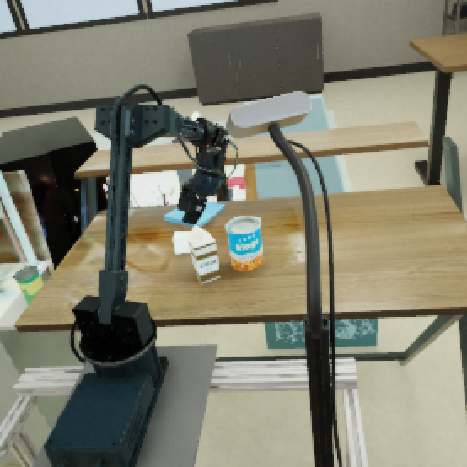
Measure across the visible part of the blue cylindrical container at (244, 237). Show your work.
Real span ≈ 10.5 cm
Edge pixels: (243, 216), (246, 271)
Apparent span = √((246 − 243)² + (271 − 216)²) = 55 px
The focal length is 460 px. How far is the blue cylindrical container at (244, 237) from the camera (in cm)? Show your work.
Distance from the camera = focal length × real span ÷ apparent span = 460 × 10.5 ÷ 55 = 87.8 cm
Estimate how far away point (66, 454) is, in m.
0.505
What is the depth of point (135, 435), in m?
0.540
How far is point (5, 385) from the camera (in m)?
1.237
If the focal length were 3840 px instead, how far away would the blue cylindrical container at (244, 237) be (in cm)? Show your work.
Distance from the camera = focal length × real span ÷ apparent span = 3840 × 10.5 ÷ 55 = 733.1 cm
